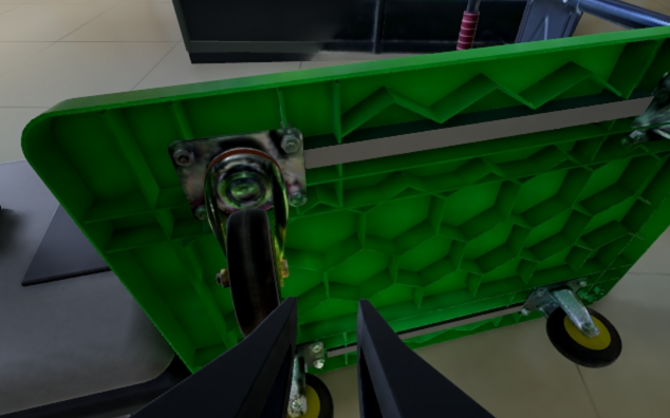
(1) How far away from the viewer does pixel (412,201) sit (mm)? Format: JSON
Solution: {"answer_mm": 378}
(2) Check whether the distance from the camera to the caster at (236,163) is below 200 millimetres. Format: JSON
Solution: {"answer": false}
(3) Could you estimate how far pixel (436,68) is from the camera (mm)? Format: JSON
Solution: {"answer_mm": 280}
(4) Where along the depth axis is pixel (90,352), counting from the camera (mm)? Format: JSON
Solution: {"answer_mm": 394}
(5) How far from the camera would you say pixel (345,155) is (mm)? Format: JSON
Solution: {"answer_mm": 283}
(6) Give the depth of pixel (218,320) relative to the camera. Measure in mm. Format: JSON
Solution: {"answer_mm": 411}
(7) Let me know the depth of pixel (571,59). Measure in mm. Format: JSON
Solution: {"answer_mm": 303}
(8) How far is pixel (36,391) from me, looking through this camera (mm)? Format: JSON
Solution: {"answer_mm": 386}
